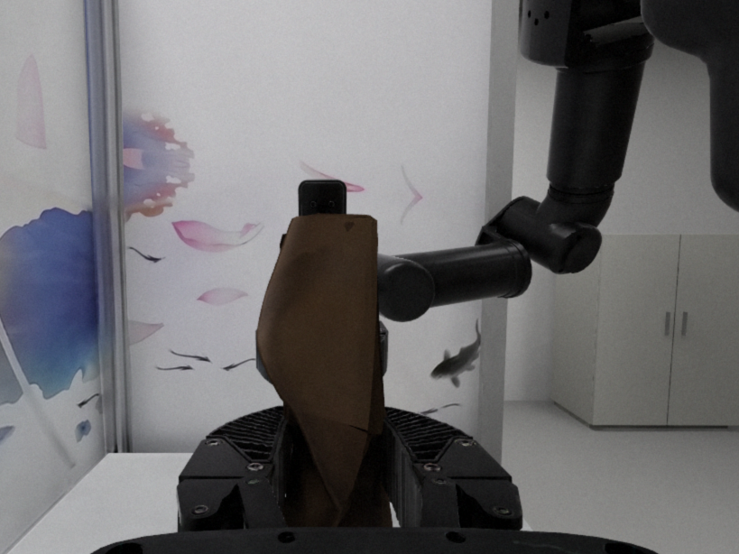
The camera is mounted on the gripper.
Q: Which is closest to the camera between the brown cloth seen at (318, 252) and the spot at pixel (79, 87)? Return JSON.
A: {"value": "brown cloth seen at (318, 252)"}
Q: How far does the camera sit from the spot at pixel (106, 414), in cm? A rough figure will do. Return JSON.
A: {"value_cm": 70}
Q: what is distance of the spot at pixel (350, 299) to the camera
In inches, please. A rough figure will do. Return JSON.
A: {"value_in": 6}
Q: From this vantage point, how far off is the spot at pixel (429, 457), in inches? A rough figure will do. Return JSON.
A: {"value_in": 5}
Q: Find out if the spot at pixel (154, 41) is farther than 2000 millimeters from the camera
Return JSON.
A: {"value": false}
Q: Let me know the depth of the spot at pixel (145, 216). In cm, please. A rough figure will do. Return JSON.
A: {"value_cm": 72}
